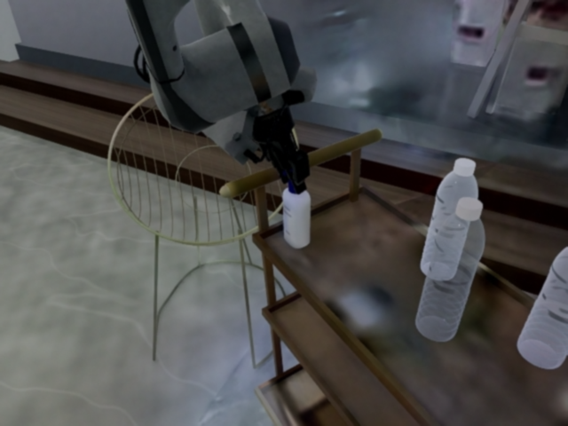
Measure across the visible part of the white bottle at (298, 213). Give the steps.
Actual size ≈ 5.2 cm
Edge pixels: (283, 213), (310, 213)
Apparent size = 310 - 283 = 27 px
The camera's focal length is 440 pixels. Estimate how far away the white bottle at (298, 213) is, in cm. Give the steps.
Distance = focal length · actual size / apparent size = 440 · 5.2 / 27 = 84.7 cm
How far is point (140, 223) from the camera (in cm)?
122.8
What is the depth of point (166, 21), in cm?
39.6
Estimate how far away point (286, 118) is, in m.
0.678
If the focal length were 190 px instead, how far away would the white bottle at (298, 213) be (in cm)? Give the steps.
Distance = focal length · actual size / apparent size = 190 · 5.2 / 27 = 36.6 cm
